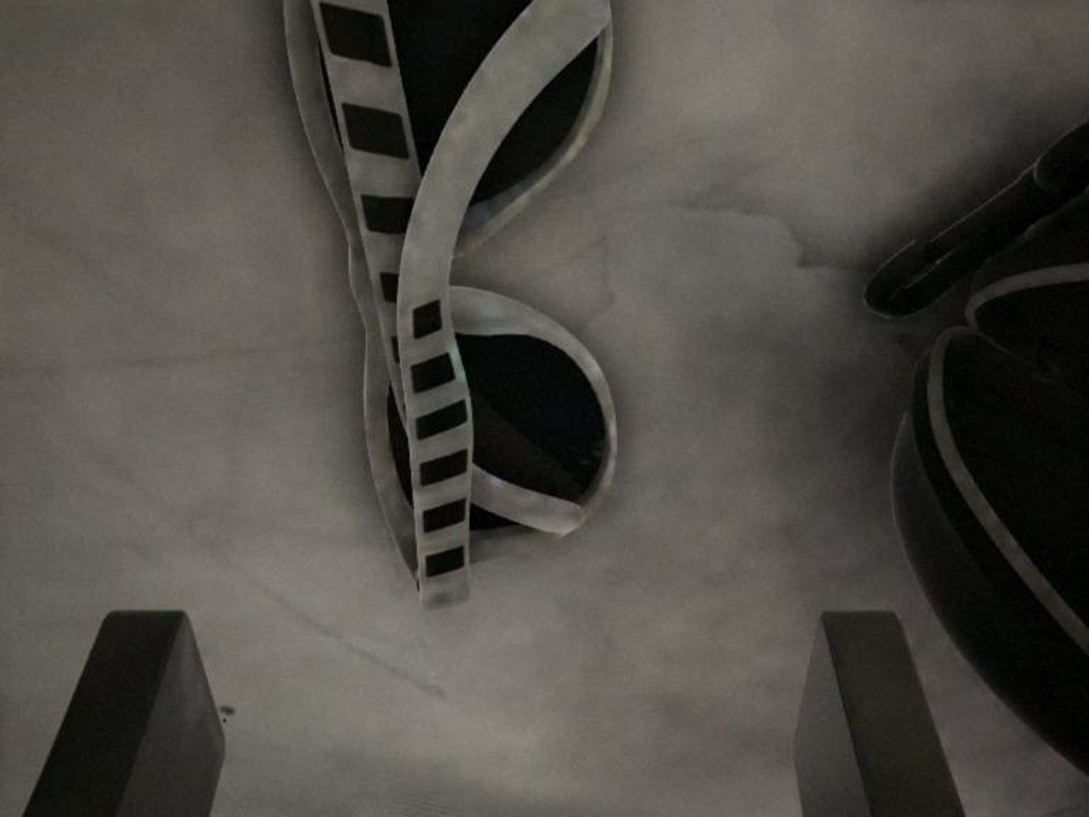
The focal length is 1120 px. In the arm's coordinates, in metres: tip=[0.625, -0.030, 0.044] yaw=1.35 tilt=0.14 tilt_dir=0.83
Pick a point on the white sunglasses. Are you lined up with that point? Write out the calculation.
White sunglasses: pixel (433, 176)
Where the gripper would land: (459, 237)
Error right in the image ≈ -0.003 m
Error up in the image ≈ 0.028 m
Image right, in the arm's axes = (cos(yaw), sin(yaw)) = (cos(1.35), sin(1.35)) = (0.219, 0.976)
Image up, in the arm's axes = (-sin(yaw), cos(yaw)) = (-0.976, 0.219)
Move = error right * image right + error up * image up = -0.003 * (0.219, 0.976) + 0.028 * (-0.976, 0.219) = (-0.028, 0.003) m
New position = tip + move = (0.625, -0.030) + (-0.028, 0.003) = (0.597, -0.027) m
Distance to move = sqrt((-0.028)^2 + 0.003^2) = 0.028 m
Lined up (within 0.02 m)? 0.028 >= 0.02, so no
